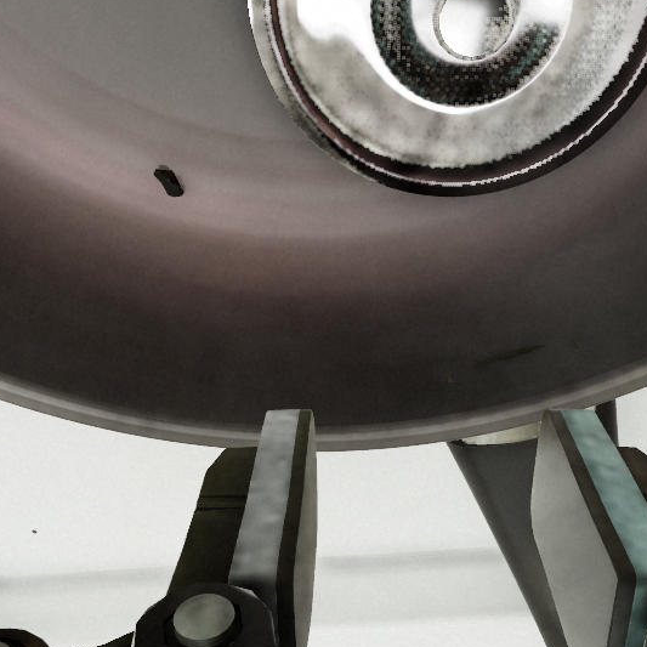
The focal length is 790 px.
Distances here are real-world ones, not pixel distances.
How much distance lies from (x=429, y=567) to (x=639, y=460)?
0.213 m

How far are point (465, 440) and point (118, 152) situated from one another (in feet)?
0.380

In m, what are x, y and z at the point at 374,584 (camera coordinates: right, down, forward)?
(0.019, 0.100, 0.296)

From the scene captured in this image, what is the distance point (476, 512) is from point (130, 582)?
140 mm

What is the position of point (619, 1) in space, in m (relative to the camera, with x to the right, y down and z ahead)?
(0.063, -0.068, 0.167)

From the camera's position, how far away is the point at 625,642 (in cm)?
7.9

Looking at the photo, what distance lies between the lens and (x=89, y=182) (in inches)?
8.17

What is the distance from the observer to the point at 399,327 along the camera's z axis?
205 mm

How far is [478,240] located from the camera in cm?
20.7

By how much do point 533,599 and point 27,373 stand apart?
5.57 inches

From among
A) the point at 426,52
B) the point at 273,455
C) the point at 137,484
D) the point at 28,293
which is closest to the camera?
the point at 273,455

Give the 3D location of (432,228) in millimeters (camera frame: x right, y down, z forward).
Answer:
(29, -25, 210)

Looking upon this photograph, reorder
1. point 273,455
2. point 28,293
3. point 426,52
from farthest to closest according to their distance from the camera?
point 28,293
point 426,52
point 273,455

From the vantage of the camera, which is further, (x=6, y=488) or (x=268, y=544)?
(x=6, y=488)

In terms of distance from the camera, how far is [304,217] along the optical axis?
0.213m

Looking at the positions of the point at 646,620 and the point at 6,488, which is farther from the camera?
the point at 6,488

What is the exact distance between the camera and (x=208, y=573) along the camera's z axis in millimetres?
84

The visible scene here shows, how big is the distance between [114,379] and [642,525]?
13.8 cm

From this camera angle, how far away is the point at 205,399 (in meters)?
0.193

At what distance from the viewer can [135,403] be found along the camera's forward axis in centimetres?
18.9

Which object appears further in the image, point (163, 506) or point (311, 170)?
point (163, 506)

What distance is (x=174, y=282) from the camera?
0.692 feet

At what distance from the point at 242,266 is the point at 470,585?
158mm
